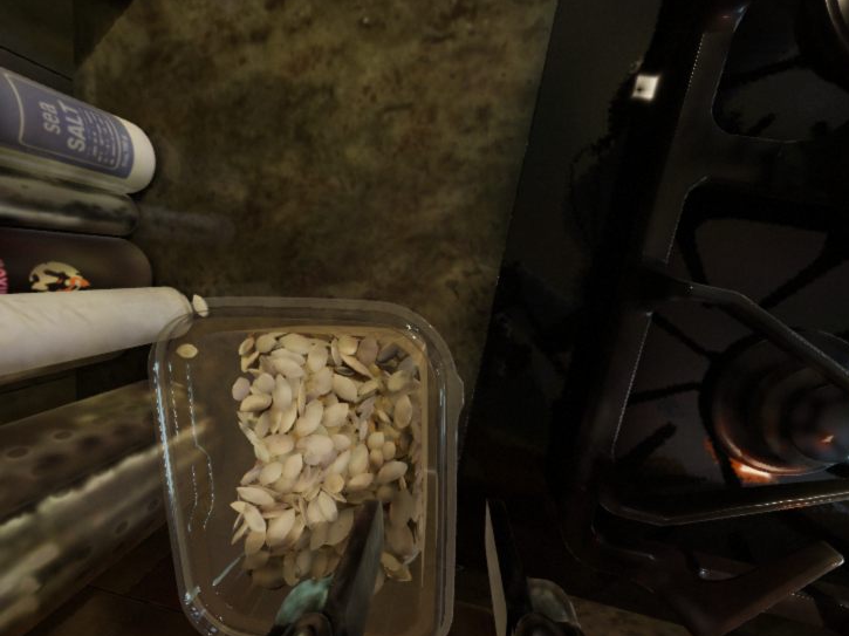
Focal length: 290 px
How far should the end effector advance along its axis to be level with the seeds at (403, 472)? Answer: 0.046 m.
Distance, please: fingertips to the small grey shaker at (76, 199). Answer: 0.260 m.
Along the line the hand is pointing, how far ahead of the fingertips does the grate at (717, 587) lie? Answer: 0.020 m.
If I want the fingers aimed exactly at the grate, how do I shift them without going forward? Answer: Right: 0.136 m / down: 0.058 m.
left or right for the seeds at (403, 472) Answer: Left.
